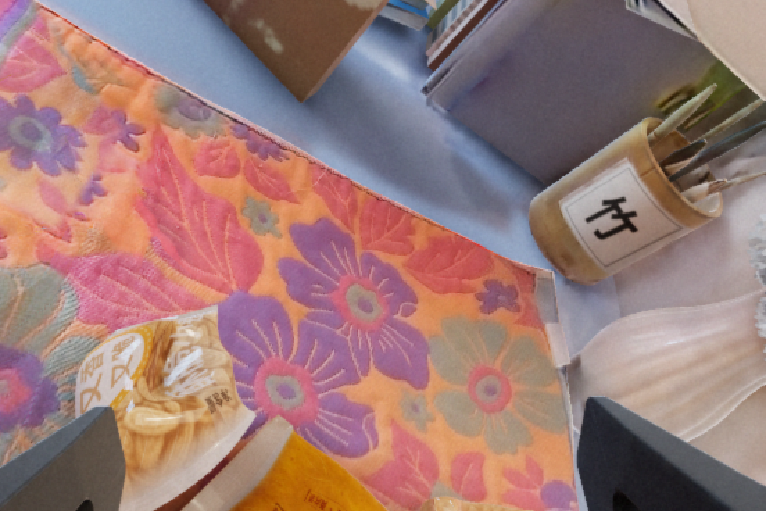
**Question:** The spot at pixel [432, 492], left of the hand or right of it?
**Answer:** Right.

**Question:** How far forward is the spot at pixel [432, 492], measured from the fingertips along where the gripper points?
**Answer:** Approximately 0.216 m.

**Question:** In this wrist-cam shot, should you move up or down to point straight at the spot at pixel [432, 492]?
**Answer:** Down.

